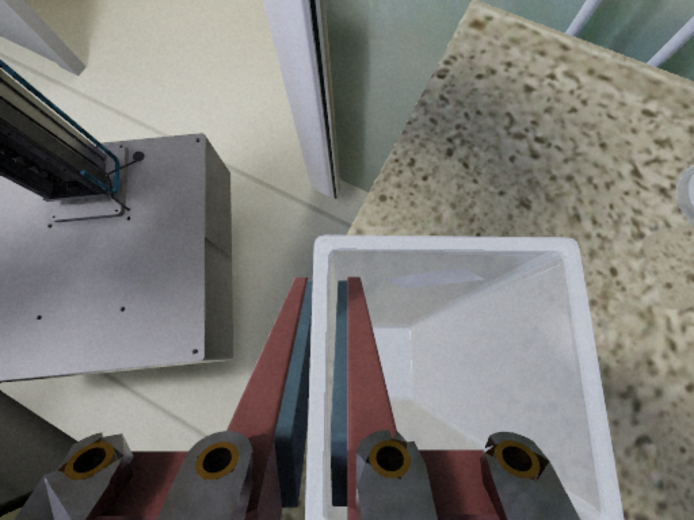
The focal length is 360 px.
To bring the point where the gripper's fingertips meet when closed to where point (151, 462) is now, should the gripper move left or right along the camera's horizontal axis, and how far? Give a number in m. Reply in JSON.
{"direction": "left", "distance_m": 0.025}

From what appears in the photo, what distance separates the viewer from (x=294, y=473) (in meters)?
0.066

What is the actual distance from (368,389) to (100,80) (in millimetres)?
1837

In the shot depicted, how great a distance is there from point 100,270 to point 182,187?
0.264 metres

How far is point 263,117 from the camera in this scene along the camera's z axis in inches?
54.29

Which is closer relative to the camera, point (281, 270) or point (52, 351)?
point (52, 351)

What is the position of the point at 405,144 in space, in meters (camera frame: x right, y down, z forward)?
(0.066, -0.129, 0.402)

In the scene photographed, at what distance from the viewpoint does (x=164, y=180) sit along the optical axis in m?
0.888

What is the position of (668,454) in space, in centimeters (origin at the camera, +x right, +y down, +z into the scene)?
(28.3, 17.1, 31.8)

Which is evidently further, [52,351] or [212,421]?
[212,421]

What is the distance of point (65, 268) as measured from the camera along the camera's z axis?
2.742 feet

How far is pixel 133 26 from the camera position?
150.4cm

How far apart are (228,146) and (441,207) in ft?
3.831

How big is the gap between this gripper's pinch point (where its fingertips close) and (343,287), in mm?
11

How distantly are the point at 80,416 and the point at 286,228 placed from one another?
0.866 m

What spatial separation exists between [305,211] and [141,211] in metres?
0.538

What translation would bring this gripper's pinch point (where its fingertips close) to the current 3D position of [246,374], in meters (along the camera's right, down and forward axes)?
(-0.312, 0.345, 1.021)

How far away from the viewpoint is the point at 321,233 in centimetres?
125.4

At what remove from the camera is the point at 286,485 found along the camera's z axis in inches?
2.64

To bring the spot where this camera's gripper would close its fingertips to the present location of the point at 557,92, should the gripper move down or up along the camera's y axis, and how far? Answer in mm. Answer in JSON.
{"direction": "up", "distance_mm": 208}

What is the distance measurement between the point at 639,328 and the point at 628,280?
46mm

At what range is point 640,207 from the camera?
377 millimetres

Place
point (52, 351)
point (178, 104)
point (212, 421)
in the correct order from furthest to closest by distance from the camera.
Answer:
1. point (178, 104)
2. point (212, 421)
3. point (52, 351)

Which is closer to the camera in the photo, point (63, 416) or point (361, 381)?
point (361, 381)

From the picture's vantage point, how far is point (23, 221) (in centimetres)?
86.8

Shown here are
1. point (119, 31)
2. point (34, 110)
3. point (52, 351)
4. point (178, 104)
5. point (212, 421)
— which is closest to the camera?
point (34, 110)

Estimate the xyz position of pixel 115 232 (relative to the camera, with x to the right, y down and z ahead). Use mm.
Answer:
(-547, -66, 856)
